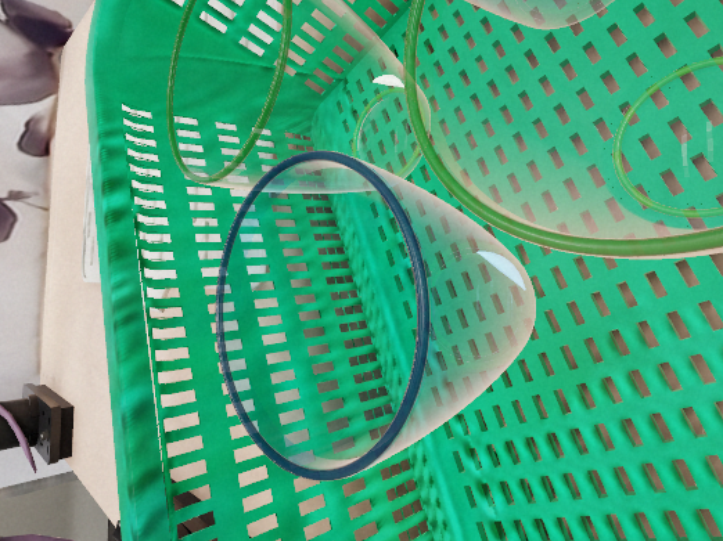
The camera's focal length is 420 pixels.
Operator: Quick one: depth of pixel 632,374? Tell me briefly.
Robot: Estimated at 12 centimeters.
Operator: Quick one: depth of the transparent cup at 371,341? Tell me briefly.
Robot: Estimated at 15 centimeters.
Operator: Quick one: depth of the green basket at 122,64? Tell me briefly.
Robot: Estimated at 18 centimeters.
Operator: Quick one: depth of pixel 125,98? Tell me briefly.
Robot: Estimated at 17 centimeters.
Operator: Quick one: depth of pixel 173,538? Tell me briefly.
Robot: Estimated at 12 centimeters.
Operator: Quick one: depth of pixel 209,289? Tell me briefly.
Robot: Estimated at 30 centimeters.
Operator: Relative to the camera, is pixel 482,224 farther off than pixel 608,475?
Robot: yes
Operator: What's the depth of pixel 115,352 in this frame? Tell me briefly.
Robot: 14 centimeters from the camera.
